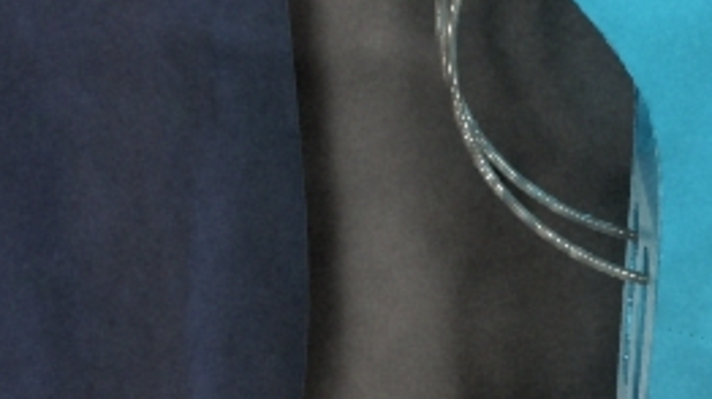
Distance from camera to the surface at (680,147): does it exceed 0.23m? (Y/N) N
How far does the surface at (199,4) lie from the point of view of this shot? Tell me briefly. It's about 0.14m away.
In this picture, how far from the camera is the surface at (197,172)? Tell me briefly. The depth is 0.14m.
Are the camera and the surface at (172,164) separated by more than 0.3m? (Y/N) N
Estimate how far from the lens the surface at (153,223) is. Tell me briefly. Looks like 0.15m.
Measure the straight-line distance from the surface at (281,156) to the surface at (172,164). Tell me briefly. Approximately 0.01m.
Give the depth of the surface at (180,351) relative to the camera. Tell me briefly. I'd say 0.15m.
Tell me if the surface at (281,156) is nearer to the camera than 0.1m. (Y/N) N
